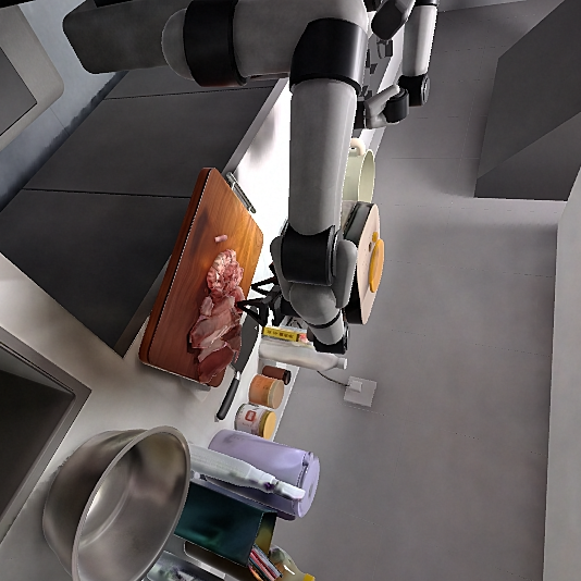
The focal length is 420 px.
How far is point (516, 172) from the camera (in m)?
1.508
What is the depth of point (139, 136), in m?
1.232
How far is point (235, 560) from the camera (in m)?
0.816
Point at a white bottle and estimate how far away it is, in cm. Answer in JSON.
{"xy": [264, 350], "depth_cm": 119.8}
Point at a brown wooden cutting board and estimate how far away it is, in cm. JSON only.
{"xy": [237, 223], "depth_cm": 93.5}
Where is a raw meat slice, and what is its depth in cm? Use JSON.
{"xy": [223, 355], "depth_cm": 90.0}
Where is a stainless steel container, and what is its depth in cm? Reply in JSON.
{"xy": [121, 496], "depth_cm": 75.8}
